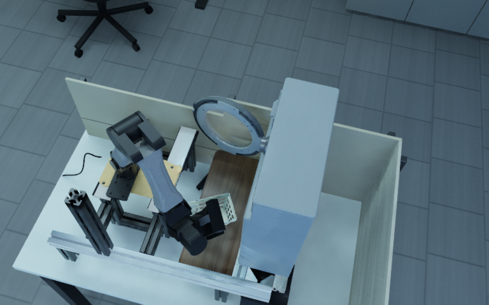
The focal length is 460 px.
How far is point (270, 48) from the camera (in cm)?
314.2
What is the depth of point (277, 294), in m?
1.404
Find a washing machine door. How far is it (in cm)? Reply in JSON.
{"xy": [234, 135], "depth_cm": 145.7}
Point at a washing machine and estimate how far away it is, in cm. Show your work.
Position in the image: (274, 245)
Endpoints: (265, 271), (316, 83)
Span in the image = √((316 - 265)² + (271 - 83)²) = 195 px
Real span ≈ 55.9 cm
Distance = focal length × real span / span in the image = 460 × 55.9 / 195 = 131.9 cm
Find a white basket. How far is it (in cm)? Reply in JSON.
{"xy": [200, 201], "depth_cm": 148.7}
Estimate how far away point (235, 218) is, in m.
1.449
